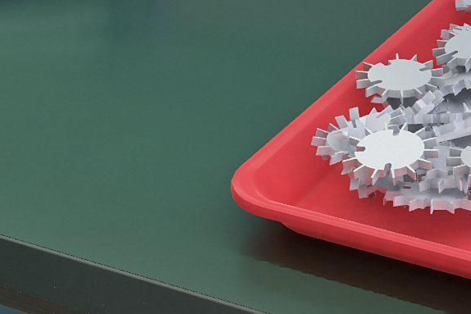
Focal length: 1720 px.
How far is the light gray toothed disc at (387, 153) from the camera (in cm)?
81.9
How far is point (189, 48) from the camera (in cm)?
103.1
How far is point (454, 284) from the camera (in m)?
0.789
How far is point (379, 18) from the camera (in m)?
1.052
